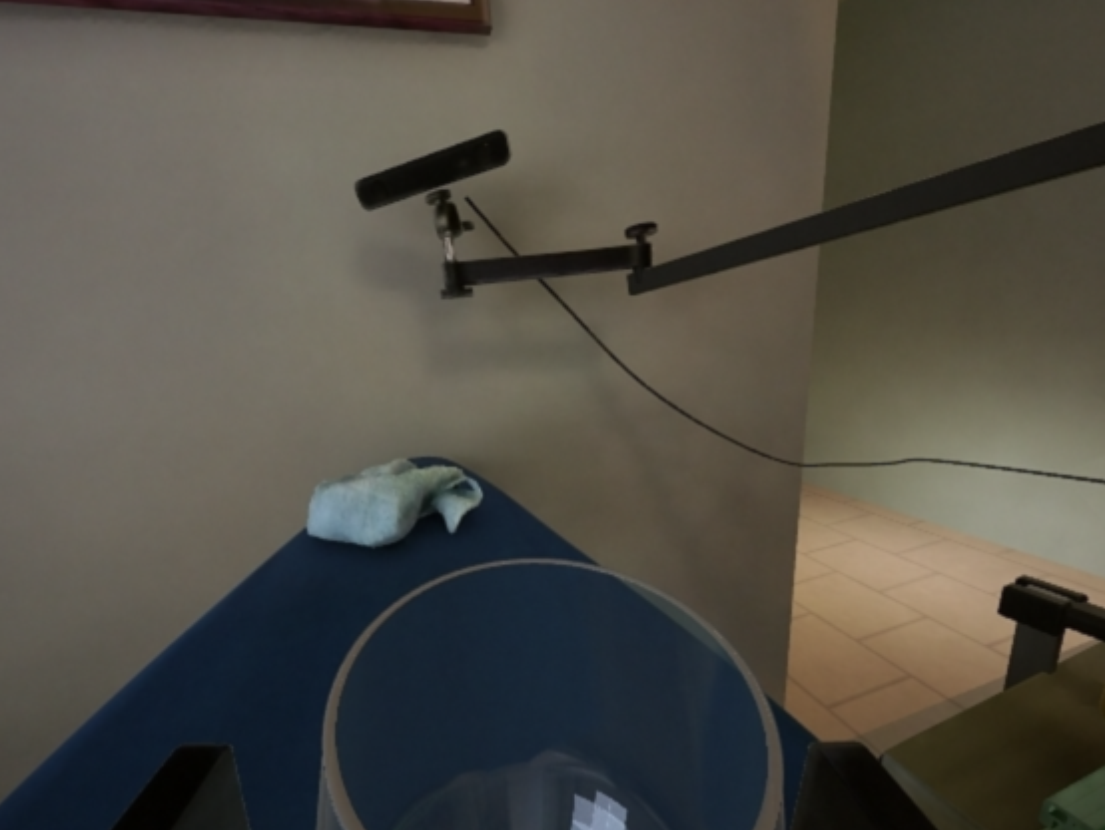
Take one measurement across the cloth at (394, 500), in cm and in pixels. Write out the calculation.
Real size ≈ 14.6 cm
Opposite edges: (309, 517), (478, 485)
Size in pixels = √((478 - 309)² + (517 - 485)²) = 172 px
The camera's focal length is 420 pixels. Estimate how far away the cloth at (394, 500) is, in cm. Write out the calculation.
Distance = focal length · real size / size in pixels = 420 · 14.6 / 172 = 35.7 cm
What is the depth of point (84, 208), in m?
0.463
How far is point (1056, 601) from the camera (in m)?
0.275
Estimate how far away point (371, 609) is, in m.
0.266
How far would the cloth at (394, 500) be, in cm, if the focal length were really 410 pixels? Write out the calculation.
Distance = focal length · real size / size in pixels = 410 · 14.6 / 172 = 34.8 cm
